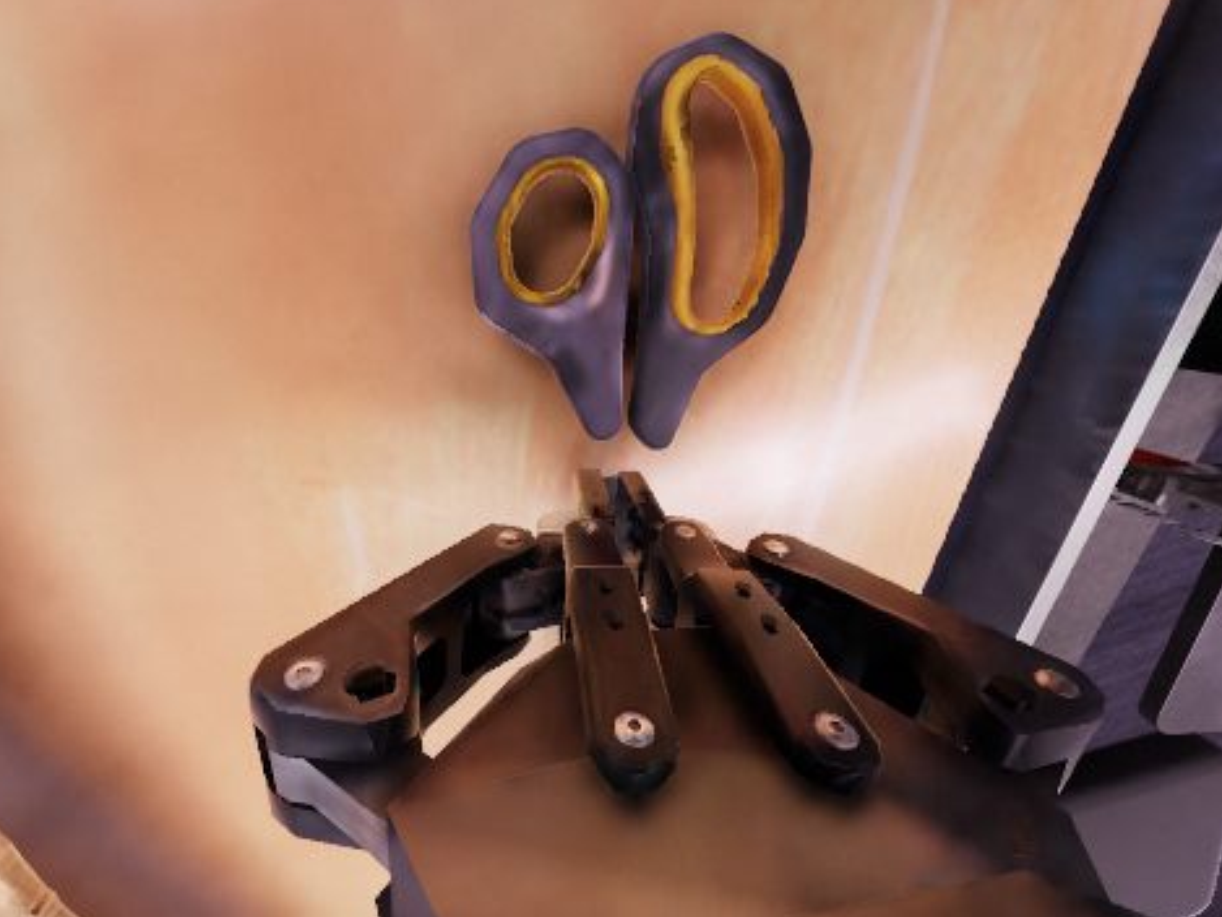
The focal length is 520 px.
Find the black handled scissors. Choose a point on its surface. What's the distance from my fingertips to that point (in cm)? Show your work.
Where the fingertips would meet: pixel (606, 501), depth ~ 16.4 cm
Black handled scissors: pixel (668, 329), depth ~ 13.8 cm
Forward = object depth - fingertip depth = 13.8 - 16.4 = -2.6 cm
Right of the fingertips ~ 1.4 cm
Down from the fingertips ~ -4.8 cm
Total distance = sqrt(forward**2 + right**2 + down**2) = sqrt((-2.6)**2 + 1.4**2 + (-4.8)**2) = 5.6 cm
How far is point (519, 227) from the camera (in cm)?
14.7
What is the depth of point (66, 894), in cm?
22.3
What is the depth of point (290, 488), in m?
0.168
